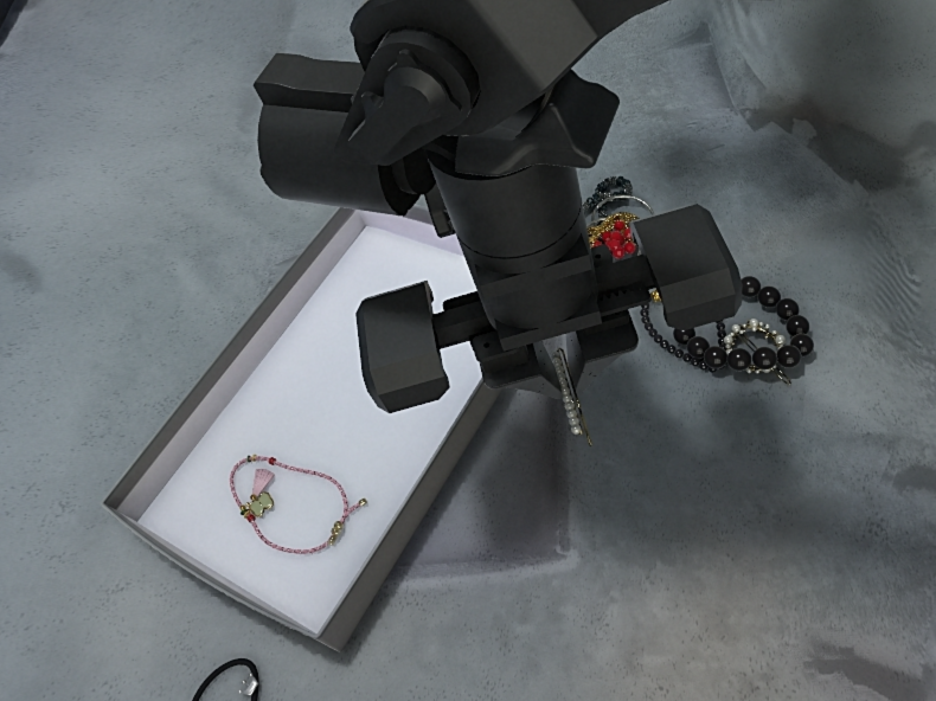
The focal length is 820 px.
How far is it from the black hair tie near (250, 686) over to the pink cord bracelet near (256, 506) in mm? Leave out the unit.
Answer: 117
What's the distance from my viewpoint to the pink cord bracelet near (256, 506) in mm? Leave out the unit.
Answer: 564
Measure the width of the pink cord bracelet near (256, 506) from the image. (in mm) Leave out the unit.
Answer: 58
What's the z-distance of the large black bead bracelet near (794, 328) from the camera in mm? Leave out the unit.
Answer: 551
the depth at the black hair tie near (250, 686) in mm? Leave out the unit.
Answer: 494
